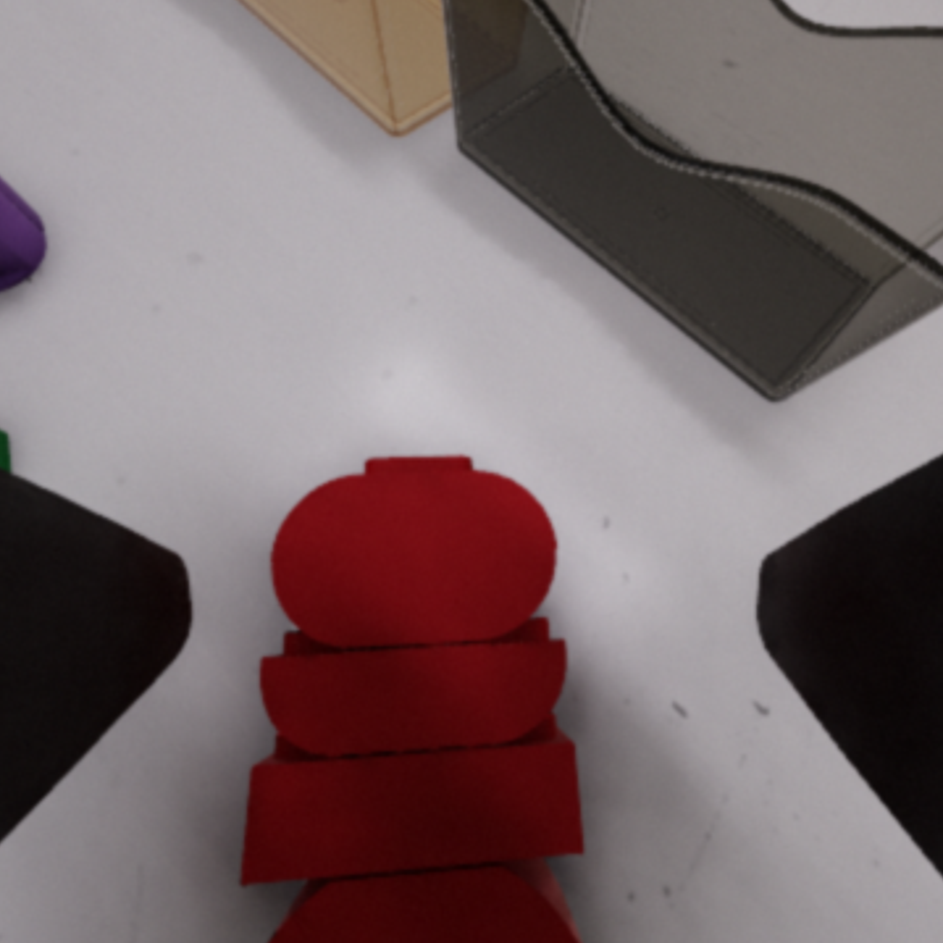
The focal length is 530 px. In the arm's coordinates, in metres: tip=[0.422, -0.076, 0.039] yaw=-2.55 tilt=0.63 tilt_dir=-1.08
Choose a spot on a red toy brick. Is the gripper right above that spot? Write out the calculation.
Red toy brick: at (403, 700)
Where the gripper would land: (465, 577)
Error right in the image ≈ -0.013 m
Error up in the image ≈ -0.025 m
Image right, in the arm's axes = (cos(yaw), sin(yaw)) = (cos(-2.55), sin(-2.55)) = (-0.830, -0.558)
Image up, in the arm's axes = (-sin(yaw), cos(yaw)) = (0.558, -0.830)
Move = error right * image right + error up * image up = -0.013 * (-0.830, -0.558) + (-0.025) * (0.558, -0.830) = (-0.003, 0.028) m
New position = tip + move = (0.422, -0.076) + (-0.003, 0.028) = (0.419, -0.048) m
Length of the move = sqrt((-0.003)^2 + 0.028^2) = 0.028 m
Lined up (within 0.02 m)? 0.028 >= 0.02, so no
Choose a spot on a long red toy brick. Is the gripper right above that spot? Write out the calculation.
Long red toy brick: at (510, 789)
Where the gripper would land: (465, 577)
Error right in the image ≈ 0.010 m
Error up in the image ≈ -0.041 m
Image right, in the arm's axes = (cos(yaw), sin(yaw)) = (cos(-2.55), sin(-2.55)) = (-0.830, -0.558)
Image up, in the arm's axes = (-sin(yaw), cos(yaw)) = (0.558, -0.830)
Move = error right * image right + error up * image up = 0.010 * (-0.830, -0.558) + (-0.041) * (0.558, -0.830) = (-0.031, 0.028) m
New position = tip + move = (0.422, -0.076) + (-0.031, 0.028) = (0.391, -0.048) m
Length of the move = sqrt((-0.031)^2 + 0.028^2) = 0.042 m
Lined up (within 0.02 m)? 0.042 >= 0.02, so no
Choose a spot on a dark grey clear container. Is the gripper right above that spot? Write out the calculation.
Dark grey clear container: at (618, 24)
Where the gripper would land: (465, 577)
Error right in the image ≈ 0.052 m
Error up in the image ≈ 0.200 m
Image right, in the arm's axes = (cos(yaw), sin(yaw)) = (cos(-2.55), sin(-2.55)) = (-0.830, -0.558)
Image up, in the arm's axes = (-sin(yaw), cos(yaw)) = (0.558, -0.830)
Move = error right * image right + error up * image up = 0.052 * (-0.830, -0.558) + 0.200 * (0.558, -0.830) = (0.068, -0.195) m
New position = tip + move = (0.422, -0.076) + (0.068, -0.195) = (0.490, -0.271) m
Length of the move = sqrt(0.068^2 + (-0.195)^2) = 0.207 m
Lined up (within 0.02 m)? 0.207 >= 0.02, so no
